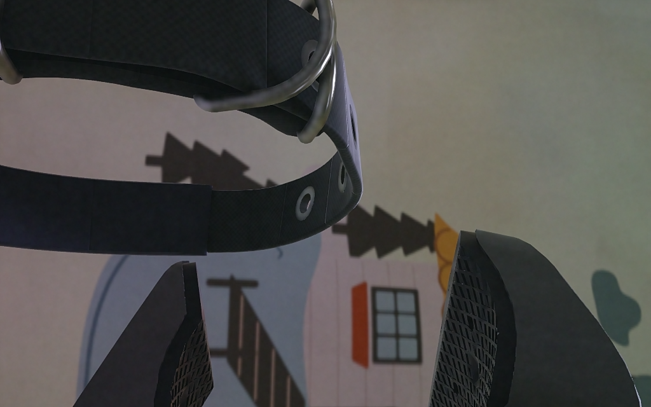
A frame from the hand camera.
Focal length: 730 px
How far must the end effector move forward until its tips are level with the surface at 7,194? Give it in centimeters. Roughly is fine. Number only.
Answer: 5
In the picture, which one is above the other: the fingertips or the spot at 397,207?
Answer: the spot at 397,207
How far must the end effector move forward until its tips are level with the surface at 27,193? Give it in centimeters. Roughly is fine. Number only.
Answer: 5
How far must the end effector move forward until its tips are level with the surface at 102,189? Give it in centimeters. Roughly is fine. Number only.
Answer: 6
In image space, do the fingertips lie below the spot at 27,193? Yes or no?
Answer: yes
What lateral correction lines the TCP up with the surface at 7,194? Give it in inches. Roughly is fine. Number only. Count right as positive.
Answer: -3
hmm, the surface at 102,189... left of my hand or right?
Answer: left
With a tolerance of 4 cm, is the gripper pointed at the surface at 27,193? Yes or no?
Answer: no
